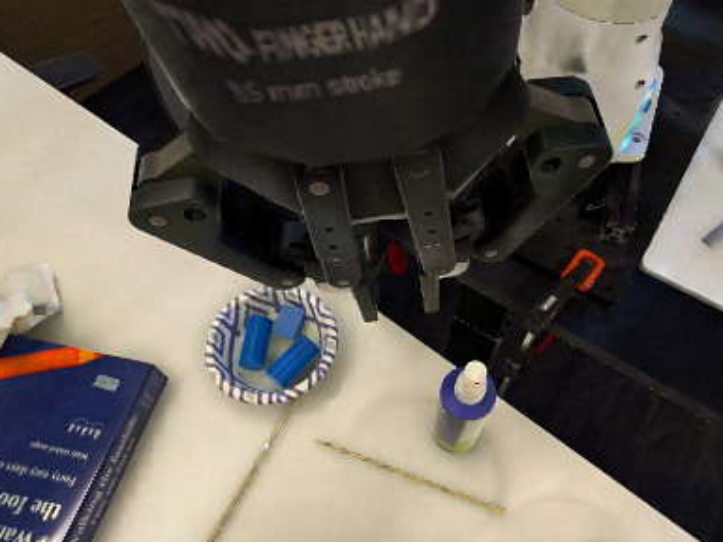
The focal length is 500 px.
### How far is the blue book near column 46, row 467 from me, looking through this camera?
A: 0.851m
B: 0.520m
B

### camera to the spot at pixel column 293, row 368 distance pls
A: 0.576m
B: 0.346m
A

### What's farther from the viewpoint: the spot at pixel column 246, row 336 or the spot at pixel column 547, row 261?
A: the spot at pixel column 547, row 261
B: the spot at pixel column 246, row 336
B

